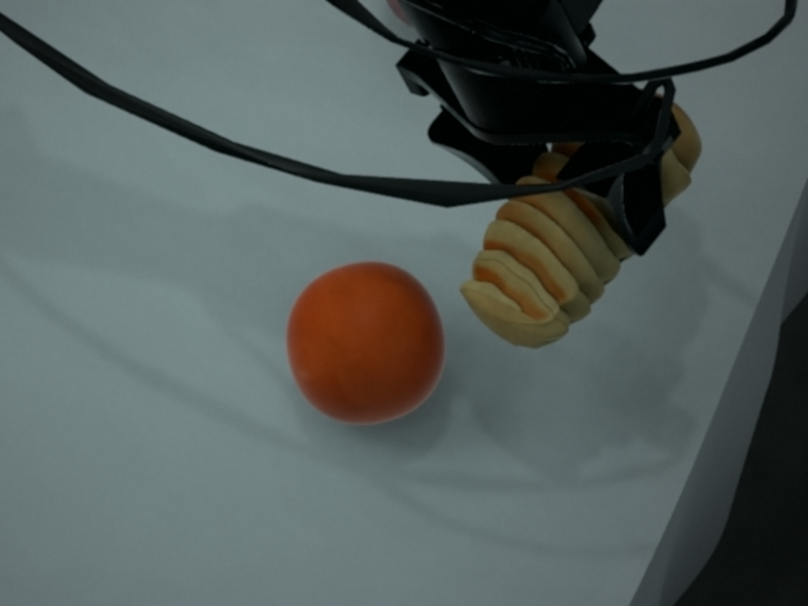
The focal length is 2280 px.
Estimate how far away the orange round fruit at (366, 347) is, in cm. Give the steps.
True size ~ 7.5 cm
Endpoints: (346, 264), (385, 421)
Apparent size = sqrt((385 - 346)**2 + (421 - 264)**2) = 162 px
Depth = focal length * true size / apparent size = 2280 * 7.5 / 162 = 105.6 cm
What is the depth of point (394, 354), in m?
1.037
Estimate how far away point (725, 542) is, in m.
1.884
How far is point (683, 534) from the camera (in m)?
1.199
